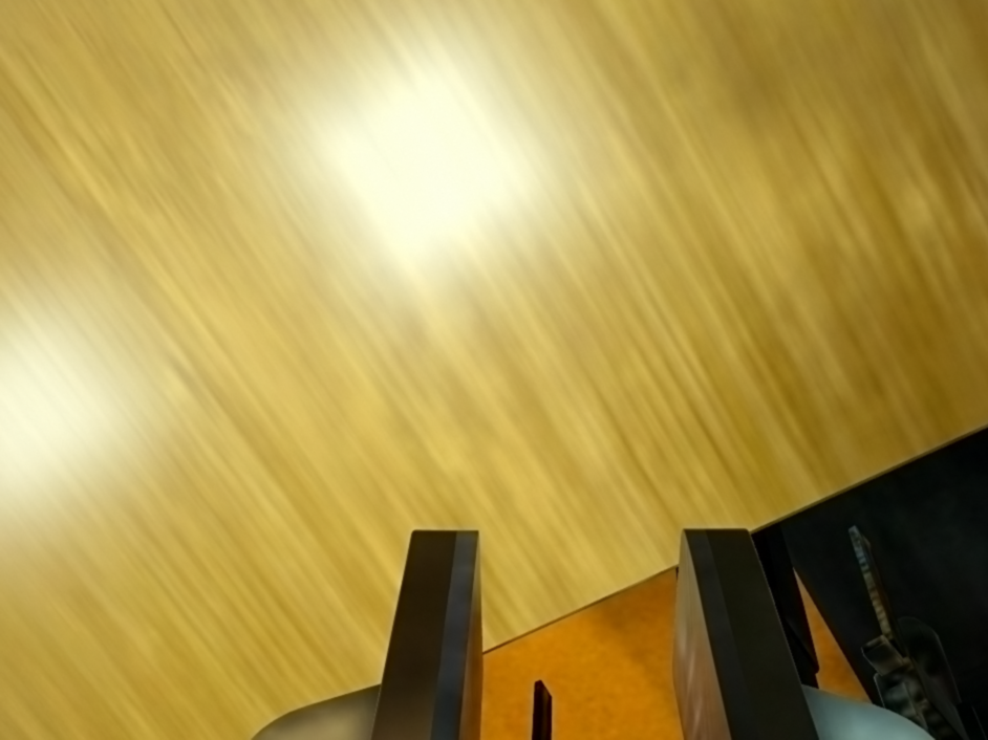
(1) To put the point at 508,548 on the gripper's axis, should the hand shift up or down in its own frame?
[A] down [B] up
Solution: A
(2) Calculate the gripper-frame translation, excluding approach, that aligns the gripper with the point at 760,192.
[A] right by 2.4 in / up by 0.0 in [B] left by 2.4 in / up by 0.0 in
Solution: A
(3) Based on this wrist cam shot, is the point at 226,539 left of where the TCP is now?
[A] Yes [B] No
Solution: A
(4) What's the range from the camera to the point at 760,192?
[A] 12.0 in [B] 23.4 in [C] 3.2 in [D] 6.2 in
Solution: A
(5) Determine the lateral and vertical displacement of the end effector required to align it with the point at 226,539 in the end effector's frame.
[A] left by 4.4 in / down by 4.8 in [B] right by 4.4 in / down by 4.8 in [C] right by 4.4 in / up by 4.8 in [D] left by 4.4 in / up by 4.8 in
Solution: A
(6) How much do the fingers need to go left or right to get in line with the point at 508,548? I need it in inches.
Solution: left by 0.6 in
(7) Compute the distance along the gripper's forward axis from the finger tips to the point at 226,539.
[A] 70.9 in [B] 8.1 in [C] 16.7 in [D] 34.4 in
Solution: B
